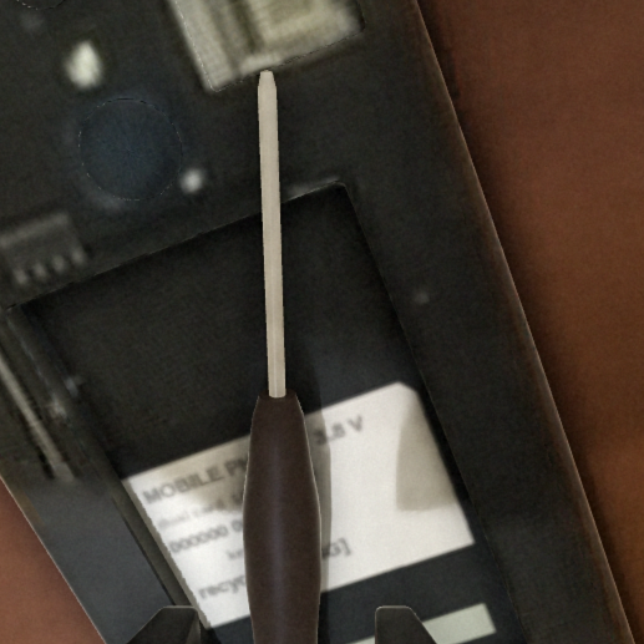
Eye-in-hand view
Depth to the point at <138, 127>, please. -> Looks like 10.2 centimeters.
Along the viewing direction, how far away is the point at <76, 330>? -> Its depth is about 11.6 centimeters.
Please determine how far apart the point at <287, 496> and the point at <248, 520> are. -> Close to 0.6 centimeters.
